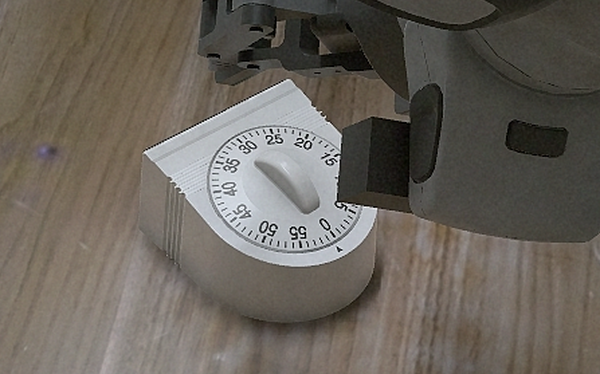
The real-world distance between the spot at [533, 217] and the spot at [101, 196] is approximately 1 foot.
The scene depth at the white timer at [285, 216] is 4 feet.
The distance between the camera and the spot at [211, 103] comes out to 4 feet.
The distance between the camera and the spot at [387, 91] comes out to 4 feet.
